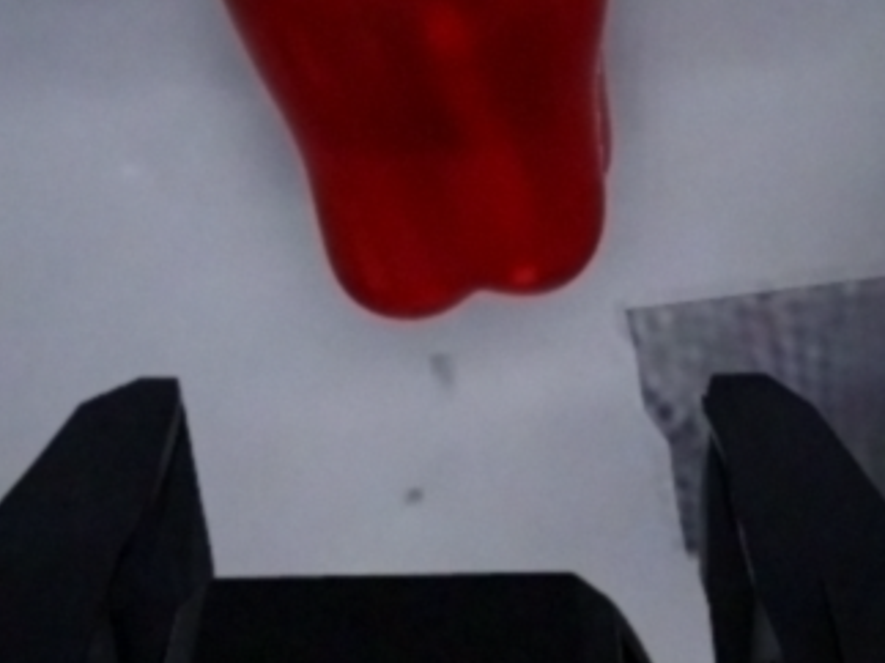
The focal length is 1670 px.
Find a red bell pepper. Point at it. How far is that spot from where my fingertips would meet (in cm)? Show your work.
Where the fingertips would meet: pixel (458, 484), depth ≈ 17.8 cm
Red bell pepper: pixel (472, 50), depth ≈ 19.9 cm
Forward = object depth - fingertip depth = 19.9 - 17.8 = 2.1 cm
Right of the fingertips ≈ 0.1 cm
Down from the fingertips ≈ -4.9 cm
Straight-line distance = √(forward² + right² + down²) = √(2.1² + 0.1² + (-4.9)²) = 5.3 cm
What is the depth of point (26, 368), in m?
0.27
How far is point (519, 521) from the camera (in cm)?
28.1
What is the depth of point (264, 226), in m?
0.26
